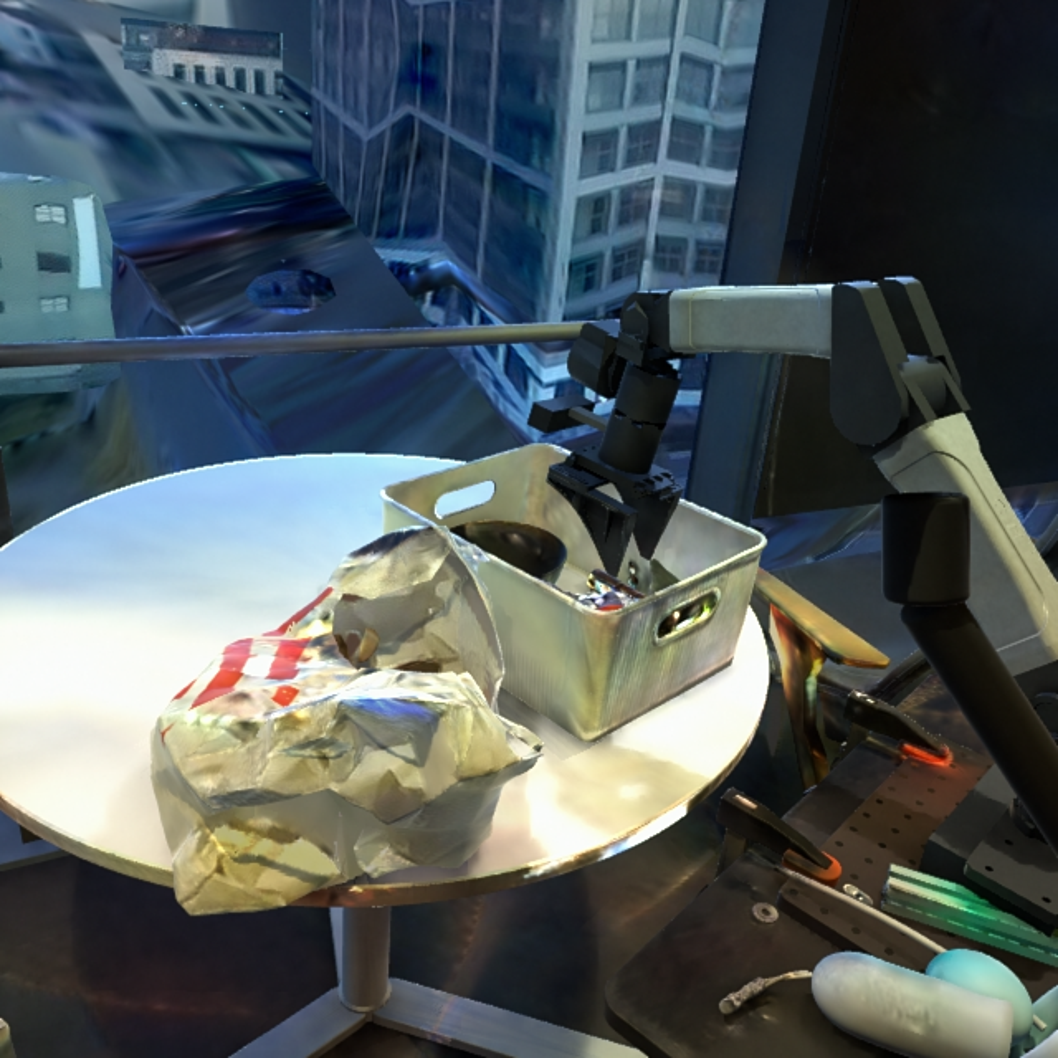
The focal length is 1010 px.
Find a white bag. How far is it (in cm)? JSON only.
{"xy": [379, 784], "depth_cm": 73.7}
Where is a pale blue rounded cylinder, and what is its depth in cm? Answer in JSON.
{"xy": [867, 997], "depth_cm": 64.0}
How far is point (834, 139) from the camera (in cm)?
200.2
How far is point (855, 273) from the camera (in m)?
2.172
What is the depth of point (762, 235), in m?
2.101
